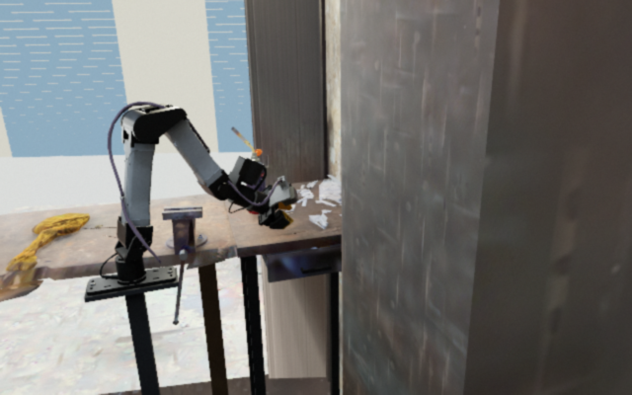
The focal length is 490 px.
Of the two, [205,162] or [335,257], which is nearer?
[205,162]

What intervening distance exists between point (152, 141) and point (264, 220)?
0.382 meters

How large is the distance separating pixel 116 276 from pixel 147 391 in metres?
0.331

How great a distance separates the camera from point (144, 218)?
1138 mm

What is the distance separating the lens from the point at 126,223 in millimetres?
1115

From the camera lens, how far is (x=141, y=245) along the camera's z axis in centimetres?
113.9

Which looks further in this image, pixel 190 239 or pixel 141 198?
pixel 190 239

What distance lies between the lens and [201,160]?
3.916ft

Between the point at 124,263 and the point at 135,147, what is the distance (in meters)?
0.272

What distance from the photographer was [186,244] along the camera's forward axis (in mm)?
1297

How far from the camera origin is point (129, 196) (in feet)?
3.651

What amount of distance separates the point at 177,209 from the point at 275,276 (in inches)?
13.89

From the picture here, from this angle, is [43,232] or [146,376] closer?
[146,376]

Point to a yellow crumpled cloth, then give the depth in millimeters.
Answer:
[51, 228], 1471 millimeters

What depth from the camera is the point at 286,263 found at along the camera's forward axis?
1469 millimetres

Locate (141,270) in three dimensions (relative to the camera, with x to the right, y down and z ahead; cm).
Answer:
(-41.5, 17.3, 117.1)

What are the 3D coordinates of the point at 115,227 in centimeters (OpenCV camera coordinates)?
(-62.6, 9.4, 153.3)

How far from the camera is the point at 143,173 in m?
1.115
